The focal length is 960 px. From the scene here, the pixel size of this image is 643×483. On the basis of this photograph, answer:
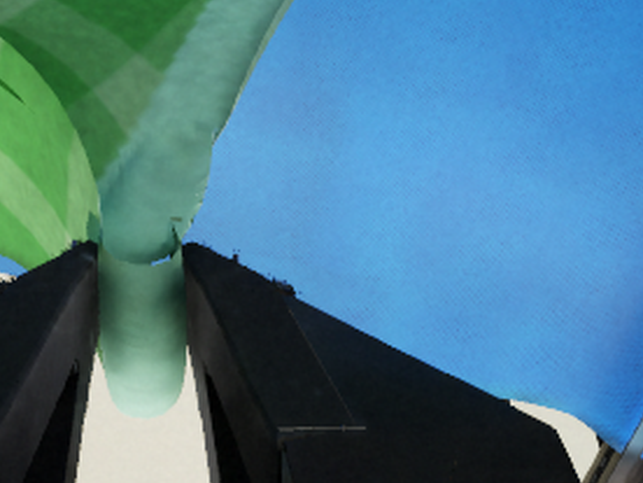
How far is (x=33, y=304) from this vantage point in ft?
0.382

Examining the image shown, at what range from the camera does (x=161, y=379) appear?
0.143 meters

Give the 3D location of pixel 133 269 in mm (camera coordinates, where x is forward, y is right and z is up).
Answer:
(138, -27, -4)

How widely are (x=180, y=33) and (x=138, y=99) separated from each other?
1.00 inches

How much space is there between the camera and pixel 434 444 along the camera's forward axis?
0.085m

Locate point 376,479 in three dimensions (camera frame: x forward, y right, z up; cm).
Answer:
(8.1, 0.4, -2.0)

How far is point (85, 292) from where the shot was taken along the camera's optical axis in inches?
5.28

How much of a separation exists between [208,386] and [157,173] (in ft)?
0.144

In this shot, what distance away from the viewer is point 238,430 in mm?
103

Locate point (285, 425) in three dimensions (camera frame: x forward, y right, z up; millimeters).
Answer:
(85, -3, -16)

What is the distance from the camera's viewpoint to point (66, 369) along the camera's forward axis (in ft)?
0.397

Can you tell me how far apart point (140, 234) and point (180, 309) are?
0.015 meters

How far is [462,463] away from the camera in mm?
84

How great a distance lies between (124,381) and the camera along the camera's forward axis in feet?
0.469

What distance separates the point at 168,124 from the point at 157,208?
2.7cm

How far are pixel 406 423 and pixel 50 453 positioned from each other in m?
0.057

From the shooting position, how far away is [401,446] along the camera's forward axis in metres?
0.085
